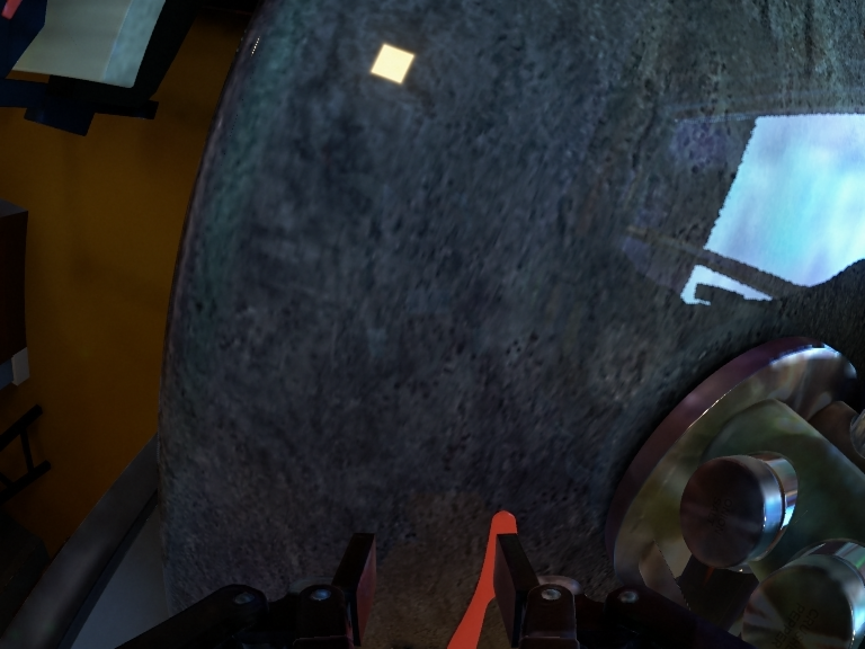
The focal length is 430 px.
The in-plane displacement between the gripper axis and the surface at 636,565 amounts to 117 mm to the right and 56 mm down.
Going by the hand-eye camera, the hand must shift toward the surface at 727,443 up.
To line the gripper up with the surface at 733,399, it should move 138 mm to the right and 46 mm up.
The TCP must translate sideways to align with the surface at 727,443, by 134 mm to the right.
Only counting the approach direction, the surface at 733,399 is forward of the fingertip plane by 27 mm.
